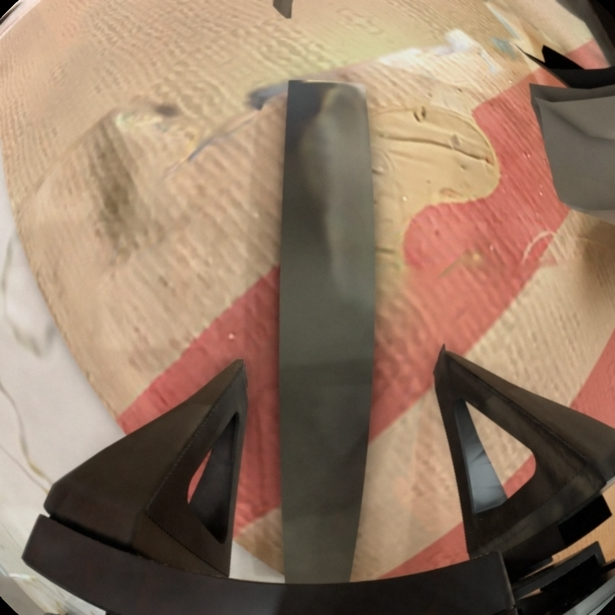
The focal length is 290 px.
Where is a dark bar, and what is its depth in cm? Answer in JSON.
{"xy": [338, 244], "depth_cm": 10.1}
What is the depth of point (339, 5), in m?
0.115
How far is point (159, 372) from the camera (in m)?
0.115
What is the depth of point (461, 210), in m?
0.117
